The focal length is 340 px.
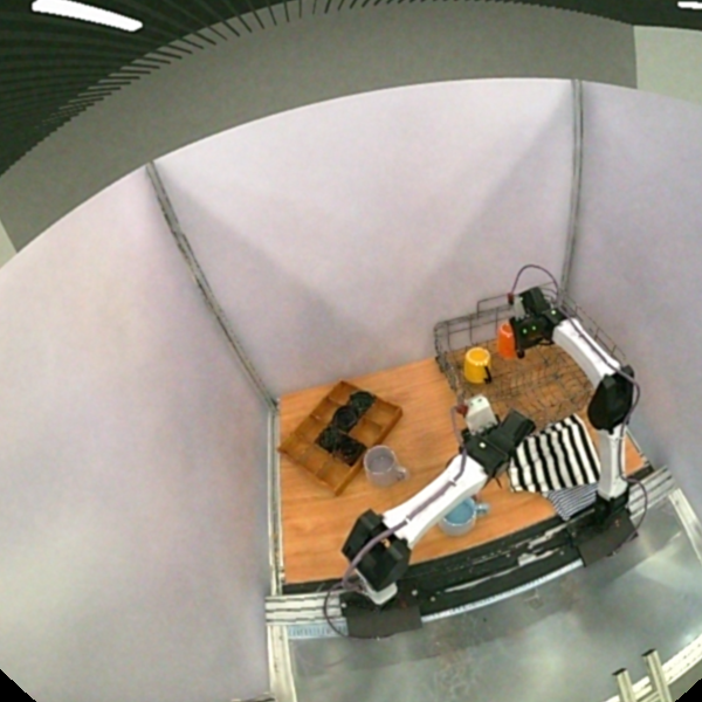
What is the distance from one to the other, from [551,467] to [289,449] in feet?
2.684

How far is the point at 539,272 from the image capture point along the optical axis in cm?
108.2

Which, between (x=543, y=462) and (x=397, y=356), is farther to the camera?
(x=397, y=356)

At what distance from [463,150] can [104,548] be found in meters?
1.142

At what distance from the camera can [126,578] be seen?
1.241 feet

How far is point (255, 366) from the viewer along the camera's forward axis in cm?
120.6

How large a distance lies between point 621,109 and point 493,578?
123.6 centimetres

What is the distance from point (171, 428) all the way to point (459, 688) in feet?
2.924

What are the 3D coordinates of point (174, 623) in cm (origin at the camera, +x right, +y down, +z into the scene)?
(-31.0, 49.5, 42.7)

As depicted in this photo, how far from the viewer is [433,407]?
3.653ft

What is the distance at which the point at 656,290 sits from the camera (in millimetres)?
657

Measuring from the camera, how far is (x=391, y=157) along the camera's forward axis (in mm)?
776

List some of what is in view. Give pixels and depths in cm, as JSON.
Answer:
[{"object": "light purple cup", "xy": [378, 468], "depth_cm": 99.4}, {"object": "yellow cup", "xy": [473, 359], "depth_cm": 105.4}, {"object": "grey wire dish rack", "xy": [441, 358], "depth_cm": 115.1}, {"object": "brown wooden compartment box", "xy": [307, 461], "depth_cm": 106.5}]

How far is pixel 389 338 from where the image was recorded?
1.196 metres

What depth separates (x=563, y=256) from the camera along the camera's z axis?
104.8cm

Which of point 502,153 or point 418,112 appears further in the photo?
point 502,153

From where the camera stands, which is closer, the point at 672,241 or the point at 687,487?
the point at 672,241

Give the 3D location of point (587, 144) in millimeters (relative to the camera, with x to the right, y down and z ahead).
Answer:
(706, -591, 714)
